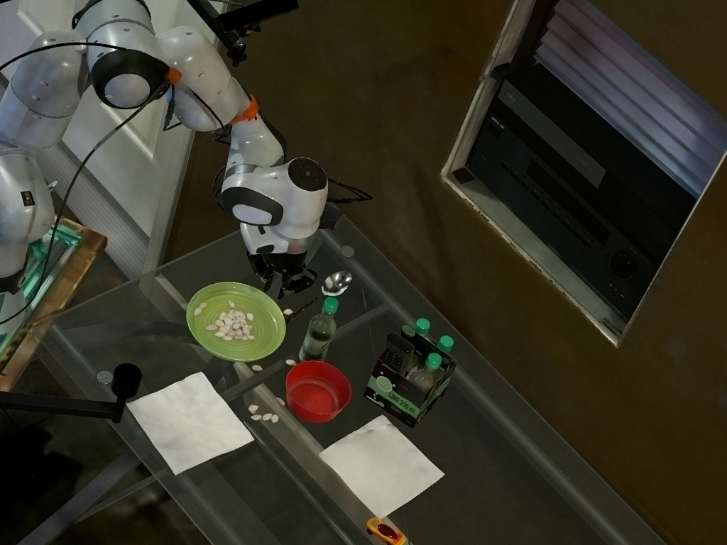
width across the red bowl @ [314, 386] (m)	0.12
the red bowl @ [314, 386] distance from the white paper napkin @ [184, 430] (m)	0.27
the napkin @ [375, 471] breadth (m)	0.17
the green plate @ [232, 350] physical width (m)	0.19
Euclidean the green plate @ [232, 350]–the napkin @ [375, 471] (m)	0.35
